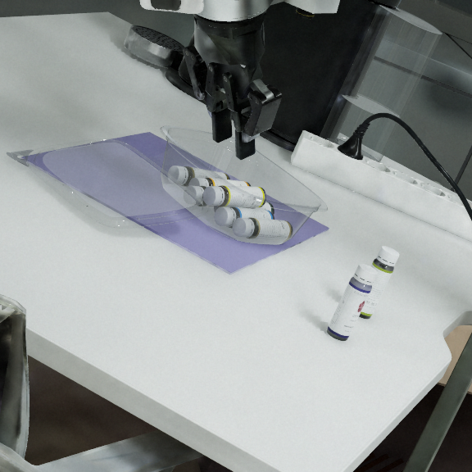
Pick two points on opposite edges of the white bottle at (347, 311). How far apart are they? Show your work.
Actual size ≈ 6.4 cm
Edges: (335, 338), (361, 282)
Size in pixels = sqrt((361 - 335)^2 + (338 - 282)^2) = 62 px
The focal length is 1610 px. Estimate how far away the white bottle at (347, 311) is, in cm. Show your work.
Distance = focal length * actual size / size in pixels = 1610 * 6.4 / 62 = 166.2 cm
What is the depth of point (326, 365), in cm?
153.2
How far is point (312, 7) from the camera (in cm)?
163.6
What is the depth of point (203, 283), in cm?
159.5
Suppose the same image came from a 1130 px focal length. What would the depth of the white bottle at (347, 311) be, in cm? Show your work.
Distance = focal length * actual size / size in pixels = 1130 * 6.4 / 62 = 116.6 cm
